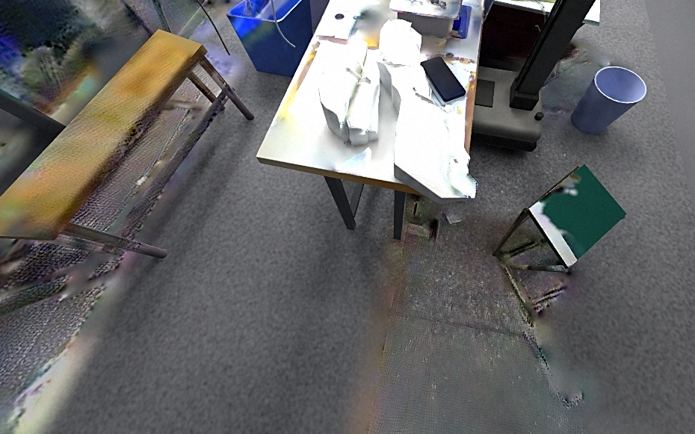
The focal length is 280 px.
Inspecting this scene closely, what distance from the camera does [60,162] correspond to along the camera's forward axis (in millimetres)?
1283

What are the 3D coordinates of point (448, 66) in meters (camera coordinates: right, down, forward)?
(0.318, -0.467, 0.805)

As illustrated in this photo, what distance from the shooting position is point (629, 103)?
1.21 metres

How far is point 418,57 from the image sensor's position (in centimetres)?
73.7

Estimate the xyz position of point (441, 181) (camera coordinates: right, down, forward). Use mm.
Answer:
(236, -87, 650)

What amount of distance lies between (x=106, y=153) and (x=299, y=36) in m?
1.22

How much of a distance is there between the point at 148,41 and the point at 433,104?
1.53 meters

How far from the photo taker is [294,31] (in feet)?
5.73

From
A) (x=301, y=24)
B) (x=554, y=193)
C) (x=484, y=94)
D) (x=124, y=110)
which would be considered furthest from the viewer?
(x=301, y=24)

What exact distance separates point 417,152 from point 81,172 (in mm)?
1318

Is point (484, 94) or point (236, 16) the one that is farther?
point (236, 16)

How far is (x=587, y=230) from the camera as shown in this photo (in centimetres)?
87.7

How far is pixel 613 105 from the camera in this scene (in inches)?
49.35

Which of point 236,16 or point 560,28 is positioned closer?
point 560,28

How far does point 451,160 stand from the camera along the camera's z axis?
0.66 meters

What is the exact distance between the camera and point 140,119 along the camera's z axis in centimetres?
134.6

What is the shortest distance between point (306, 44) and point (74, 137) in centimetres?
132.7
